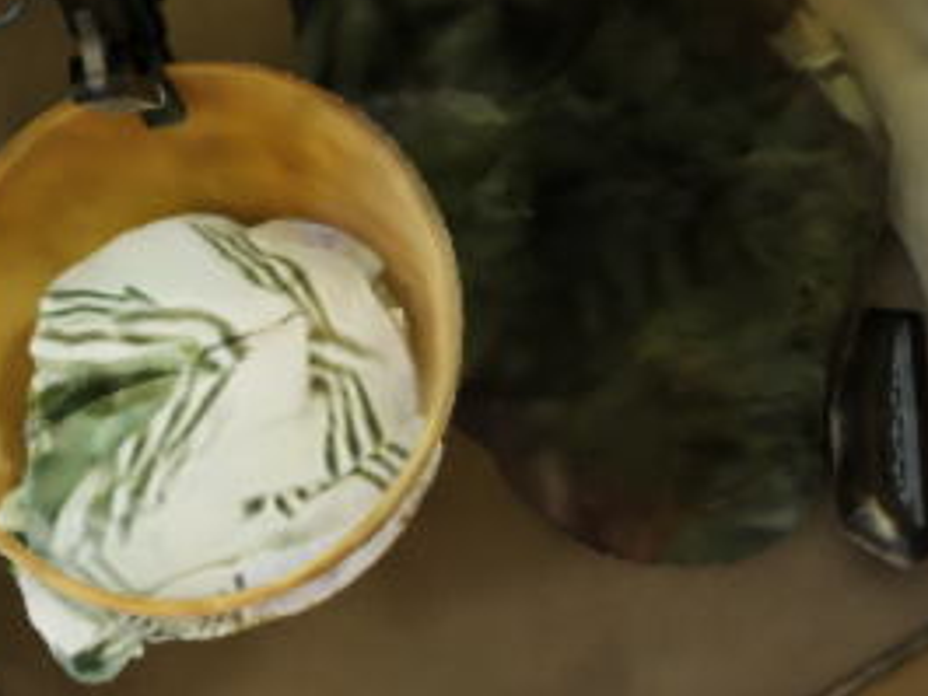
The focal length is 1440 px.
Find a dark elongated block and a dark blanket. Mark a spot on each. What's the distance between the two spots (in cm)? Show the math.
Dark elongated block: at (891, 452), depth ~ 76.7 cm
Dark blanket: at (663, 274), depth ~ 84.9 cm
Gap in the image plane ~ 14.4 cm
Depth gap = 84.9 - 76.7 = 8.2 cm
Straight-line distance = sqrt(gap in the image plane**2 + depth gap**2) = sqrt(14.4**2 + 8.2**2) = 16.6 cm
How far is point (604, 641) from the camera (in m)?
0.814
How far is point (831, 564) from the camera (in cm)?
80.1
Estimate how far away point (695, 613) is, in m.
0.808
